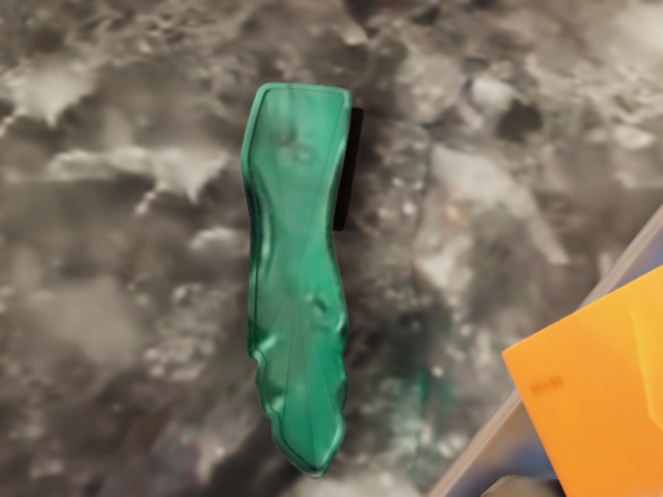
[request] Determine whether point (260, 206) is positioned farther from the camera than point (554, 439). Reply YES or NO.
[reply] YES
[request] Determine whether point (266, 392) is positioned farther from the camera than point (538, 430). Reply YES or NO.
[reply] YES
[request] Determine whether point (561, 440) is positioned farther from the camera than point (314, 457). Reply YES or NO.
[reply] NO
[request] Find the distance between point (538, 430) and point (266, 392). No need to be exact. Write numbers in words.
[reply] sixteen centimetres
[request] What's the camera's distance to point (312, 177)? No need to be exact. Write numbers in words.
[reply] thirty-eight centimetres
